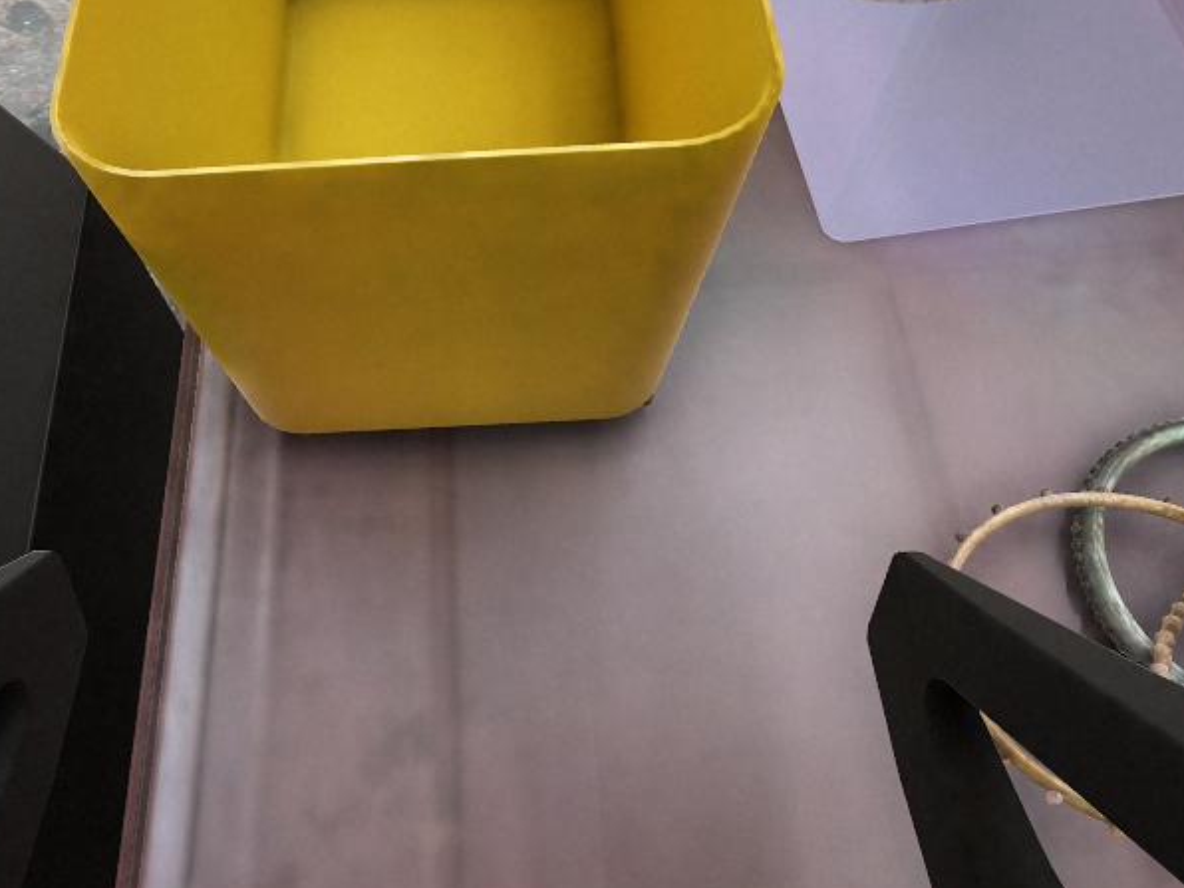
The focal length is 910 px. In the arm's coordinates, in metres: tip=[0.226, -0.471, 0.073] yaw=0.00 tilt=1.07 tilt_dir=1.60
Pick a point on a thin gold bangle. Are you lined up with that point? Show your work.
Thin gold bangle: pixel (1075, 499)
Where the gripper would land if lowered straight down: (490, 673)
Error right in the image ≈ 0.093 m
Error up in the image ≈ 0.025 m
Image right, in the arm's axes = (cos(yaw), sin(yaw)) = (cos(0.00), sin(0.00)) = (1.000, 0.000)
Image up, in the arm's axes = (-sin(yaw), cos(yaw)) = (0.000, 1.000)
Move = error right × image right + error up × image up = 0.093 × (1.000, 0.000) + 0.025 × (0.000, 1.000) = (0.093, 0.025) m
New position = tip + move = (0.226, -0.471) + (0.093, 0.025) = (0.319, -0.446) m
Distance to move = √(0.093² + 0.025²) = 0.096 m
Lined up (within 0.02 m)? 0.096 ≥ 0.02, so no
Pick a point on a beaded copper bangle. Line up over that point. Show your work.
Beaded copper bangle: pixel (1173, 632)
Where the gripper would land if lowered straight down: (490, 673)
Error right in the image ≈ 0.102 m
Error up in the image ≈ 0.003 m
Image right, in the arm's axes = (cos(yaw), sin(yaw)) = (cos(0.00), sin(0.00)) = (1.000, 0.000)
Image up, in the arm's axes = (-sin(yaw), cos(yaw)) = (0.000, 1.000)
Move = error right × image right + error up × image up = 0.102 × (1.000, 0.000) + 0.003 × (0.000, 1.000) = (0.102, 0.003) m
New position = tip + move = (0.226, -0.471) + (0.102, 0.003) = (0.328, -0.468) m
Distance to move = √(0.102² + 0.003²) = 0.102 m
Lined up before the move (within 0.02 m)? 0.102 ≥ 0.02, so no
